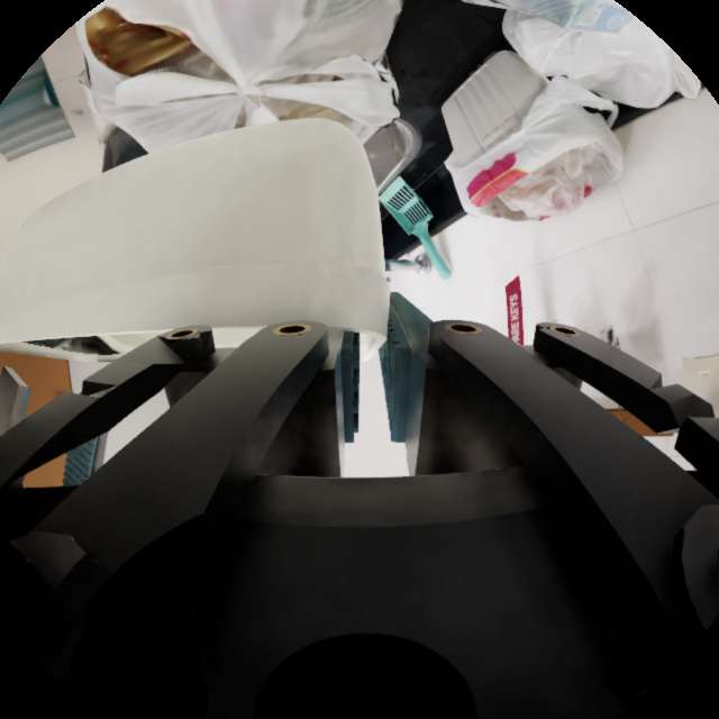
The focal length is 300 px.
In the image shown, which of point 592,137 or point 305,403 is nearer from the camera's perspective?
point 305,403

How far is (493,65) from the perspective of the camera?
225mm

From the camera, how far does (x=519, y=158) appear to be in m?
0.24

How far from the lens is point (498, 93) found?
23.8 centimetres

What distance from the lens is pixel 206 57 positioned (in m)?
0.09

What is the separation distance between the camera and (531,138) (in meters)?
0.22

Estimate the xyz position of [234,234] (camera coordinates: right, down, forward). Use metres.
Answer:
(-0.029, -0.029, 0.062)

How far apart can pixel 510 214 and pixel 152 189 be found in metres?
0.46

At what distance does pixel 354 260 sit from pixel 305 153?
0.04m

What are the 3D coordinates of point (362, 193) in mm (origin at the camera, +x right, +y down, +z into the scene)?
(1, -43, 70)

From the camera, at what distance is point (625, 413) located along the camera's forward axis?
1.005 feet

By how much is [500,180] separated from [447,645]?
376mm

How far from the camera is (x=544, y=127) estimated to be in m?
0.20

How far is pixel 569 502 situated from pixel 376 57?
0.26 meters

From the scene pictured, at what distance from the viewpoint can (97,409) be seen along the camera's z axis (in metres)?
0.02

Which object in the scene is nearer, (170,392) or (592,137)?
(170,392)

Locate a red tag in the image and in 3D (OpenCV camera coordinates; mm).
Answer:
[516,290], at (238, -105, 412)

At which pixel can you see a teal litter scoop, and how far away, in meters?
(443, 271), 0.595 meters

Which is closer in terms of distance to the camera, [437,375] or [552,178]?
[437,375]
